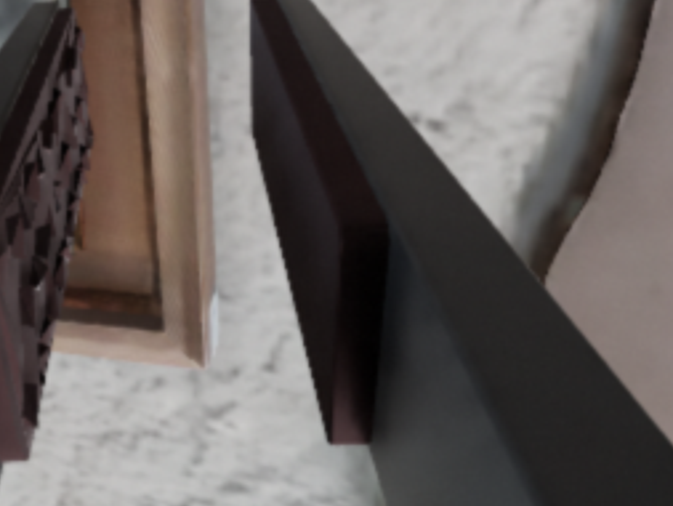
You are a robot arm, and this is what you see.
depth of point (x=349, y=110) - 59 mm.
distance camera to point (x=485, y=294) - 40 mm.
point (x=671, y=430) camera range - 179 mm.
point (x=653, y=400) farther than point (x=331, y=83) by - 116 mm.
